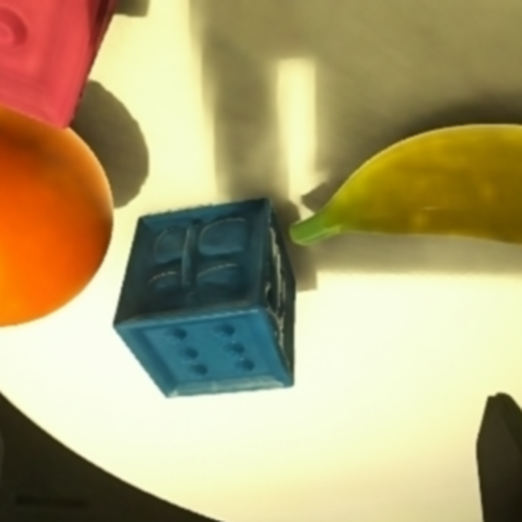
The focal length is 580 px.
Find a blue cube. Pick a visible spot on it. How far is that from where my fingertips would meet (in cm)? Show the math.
Where the fingertips would meet: at (239, 421), depth ≈ 9.0 cm
Blue cube: at (219, 264), depth ≈ 21.1 cm
Forward = object depth − fingertip depth = 21.1 − 9.0 = 12.1 cm
Right of the fingertips ≈ -1.2 cm
Down from the fingertips ≈ -2.8 cm
Total distance = √(forward² + right² + down²) = √(12.1² + (-1.2)² + (-2.8)²) = 12.5 cm
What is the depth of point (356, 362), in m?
0.318
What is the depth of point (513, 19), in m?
0.166
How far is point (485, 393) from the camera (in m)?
0.340
